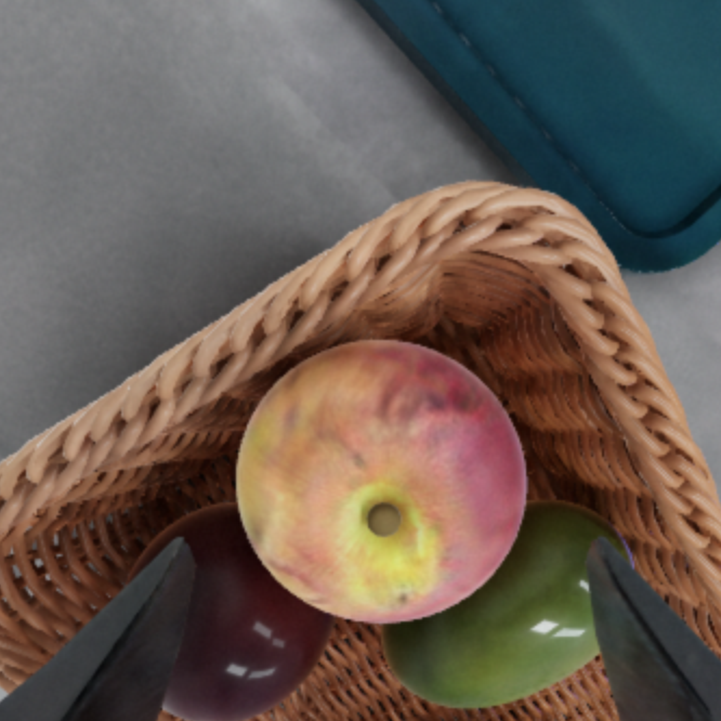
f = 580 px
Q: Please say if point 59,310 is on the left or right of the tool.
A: left
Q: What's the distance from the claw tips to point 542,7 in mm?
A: roughly 149 mm
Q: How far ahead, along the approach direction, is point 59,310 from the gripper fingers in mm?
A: roughly 85 mm
